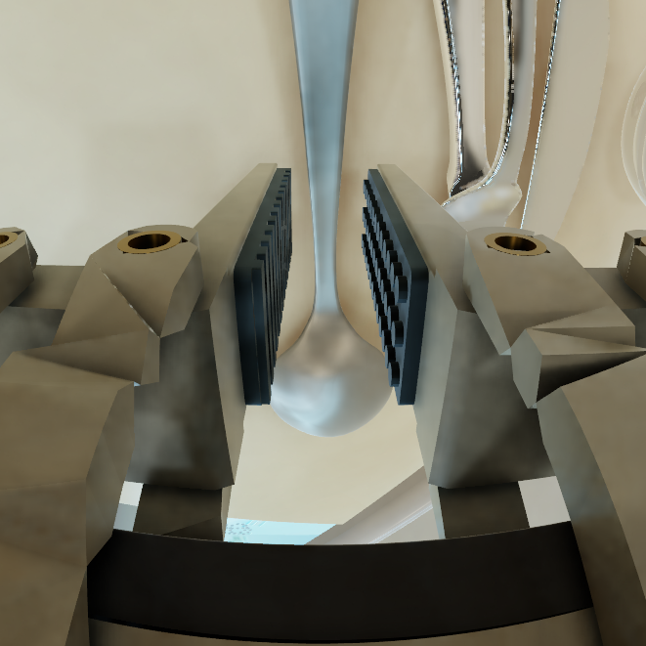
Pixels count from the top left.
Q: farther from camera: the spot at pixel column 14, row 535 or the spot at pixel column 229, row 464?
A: the spot at pixel column 229, row 464
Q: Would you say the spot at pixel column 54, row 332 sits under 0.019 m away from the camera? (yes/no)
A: no
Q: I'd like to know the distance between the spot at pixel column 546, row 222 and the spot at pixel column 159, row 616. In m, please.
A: around 0.157 m
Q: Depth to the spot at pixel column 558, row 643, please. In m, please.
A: around 0.016 m
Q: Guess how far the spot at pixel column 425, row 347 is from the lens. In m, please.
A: around 0.054 m
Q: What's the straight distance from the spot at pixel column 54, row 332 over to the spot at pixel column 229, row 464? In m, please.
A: around 0.022 m
